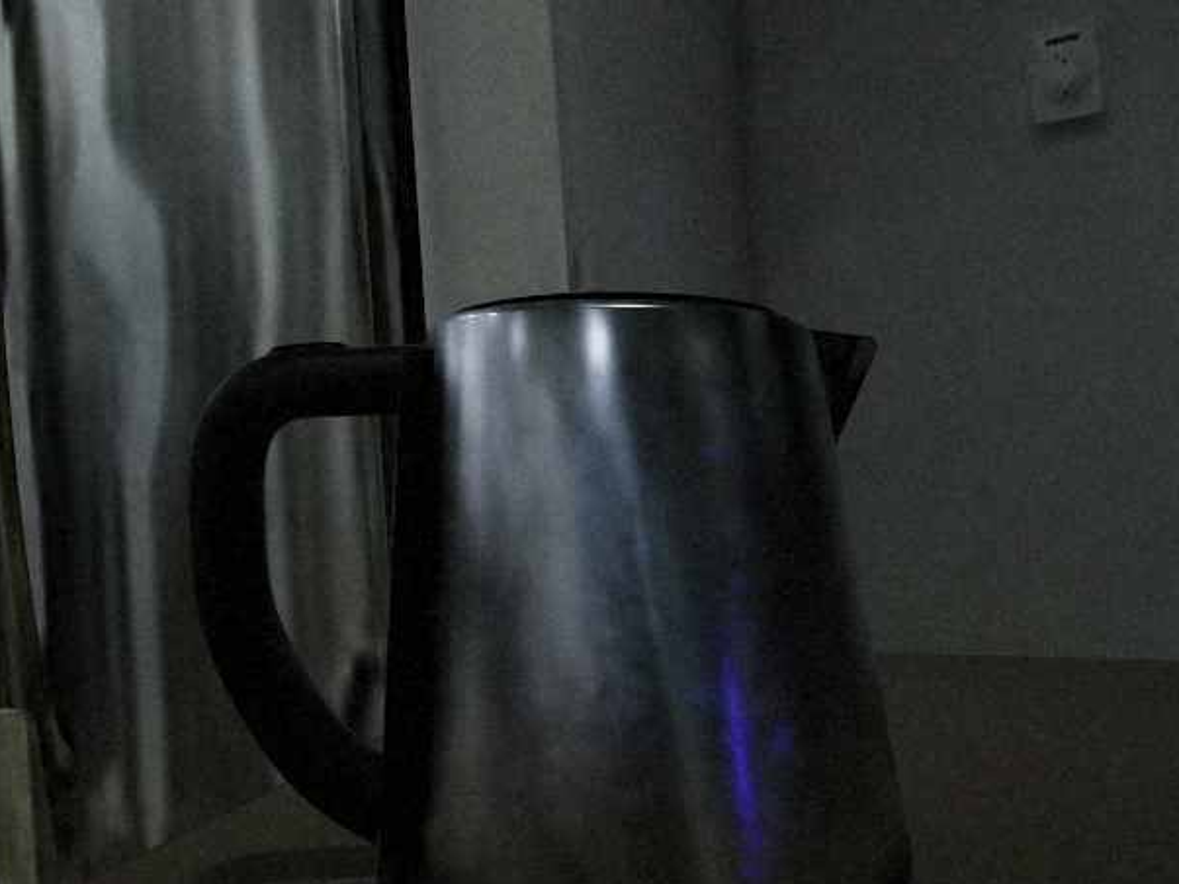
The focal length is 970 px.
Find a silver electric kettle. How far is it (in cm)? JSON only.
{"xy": [614, 482], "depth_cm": 22.4}
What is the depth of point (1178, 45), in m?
1.12
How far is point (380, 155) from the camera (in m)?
0.75
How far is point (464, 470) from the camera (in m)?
0.24
